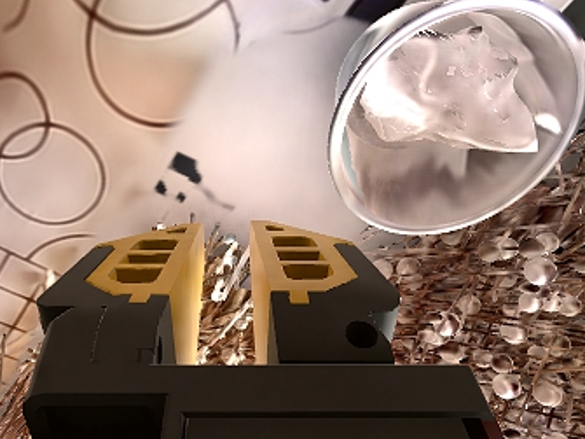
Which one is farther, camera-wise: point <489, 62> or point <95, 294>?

That would be point <489, 62>.

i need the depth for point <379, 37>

Its depth is about 0.163 m.

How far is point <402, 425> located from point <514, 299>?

Best guess: 0.184 m.

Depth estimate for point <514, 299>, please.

The camera is 0.243 m from point <514, 299>.

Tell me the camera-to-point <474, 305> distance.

It's roughly 0.232 m from the lens.

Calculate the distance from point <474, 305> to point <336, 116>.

Close to 0.118 m.

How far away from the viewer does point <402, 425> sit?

0.078 m, roughly.

